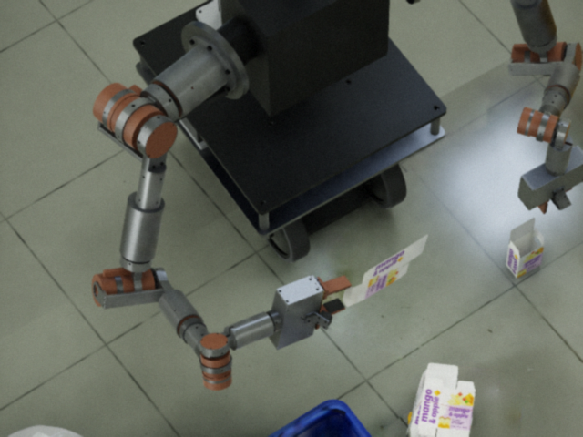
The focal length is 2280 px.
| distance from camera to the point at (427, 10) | 17.7 feet. |
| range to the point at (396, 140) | 15.6 feet. |
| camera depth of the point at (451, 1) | 17.7 feet. |
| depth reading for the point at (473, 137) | 17.1 feet. |
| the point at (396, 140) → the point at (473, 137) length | 1.6 feet. |
